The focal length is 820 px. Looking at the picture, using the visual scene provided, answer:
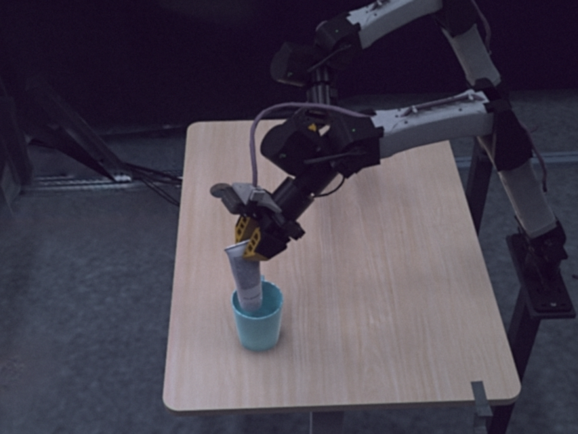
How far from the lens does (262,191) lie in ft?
3.937

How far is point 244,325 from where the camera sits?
4.546 feet

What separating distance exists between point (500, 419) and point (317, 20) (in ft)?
5.210

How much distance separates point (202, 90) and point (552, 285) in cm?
171.2

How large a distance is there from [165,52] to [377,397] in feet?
5.748

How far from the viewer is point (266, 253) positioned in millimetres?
1275

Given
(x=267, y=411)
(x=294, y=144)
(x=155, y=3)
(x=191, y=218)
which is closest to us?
(x=294, y=144)

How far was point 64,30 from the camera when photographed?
8.745 ft

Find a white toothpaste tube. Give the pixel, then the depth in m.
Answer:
[249, 270], 1.313 m

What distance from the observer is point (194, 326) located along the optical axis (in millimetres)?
1481

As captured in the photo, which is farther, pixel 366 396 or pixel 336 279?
pixel 336 279

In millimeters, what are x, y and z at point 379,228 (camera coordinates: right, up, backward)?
(185, -23, -1668)

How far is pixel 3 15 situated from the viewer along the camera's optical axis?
2719 millimetres

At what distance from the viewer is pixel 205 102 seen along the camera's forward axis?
2957 millimetres

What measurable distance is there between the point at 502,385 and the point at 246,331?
1.455 feet

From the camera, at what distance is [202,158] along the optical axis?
1.838 metres

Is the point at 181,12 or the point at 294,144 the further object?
the point at 181,12

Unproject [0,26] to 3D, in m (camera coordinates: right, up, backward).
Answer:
(-0.965, 0.635, -2.727)
